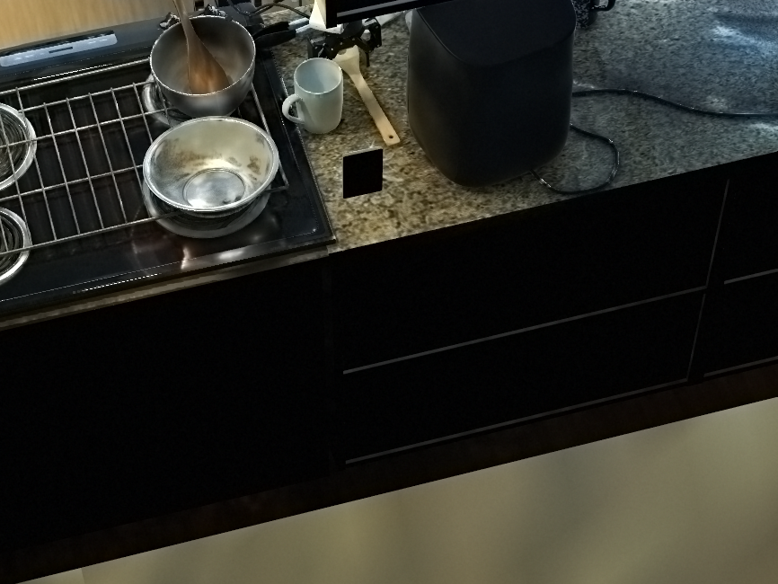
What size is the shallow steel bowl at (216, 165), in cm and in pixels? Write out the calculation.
Real size ≈ 24.4 cm
Edge pixels: (143, 166), (278, 166)
Apparent size = 278 − 143 = 135 px
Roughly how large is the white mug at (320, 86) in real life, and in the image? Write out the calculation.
Real size ≈ 14.2 cm
Edge pixels: (305, 129), (330, 60)
Apparent size = √((330 − 305)² + (129 − 60)²) = 73 px
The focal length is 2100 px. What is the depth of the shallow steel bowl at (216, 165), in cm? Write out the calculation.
Depth = focal length × real size ÷ apparent size = 2100 × 24.4 ÷ 135 = 379.6 cm
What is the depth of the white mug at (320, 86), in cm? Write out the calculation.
Depth = focal length × real size ÷ apparent size = 2100 × 14.2 ÷ 73 = 408.5 cm
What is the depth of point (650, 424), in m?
4.55
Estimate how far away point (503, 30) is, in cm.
363.1
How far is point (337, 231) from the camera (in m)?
3.81
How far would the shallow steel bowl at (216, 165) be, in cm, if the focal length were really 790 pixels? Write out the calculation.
Depth = focal length × real size ÷ apparent size = 790 × 24.4 ÷ 135 = 142.8 cm
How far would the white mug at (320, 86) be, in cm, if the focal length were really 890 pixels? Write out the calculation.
Depth = focal length × real size ÷ apparent size = 890 × 14.2 ÷ 73 = 173.1 cm
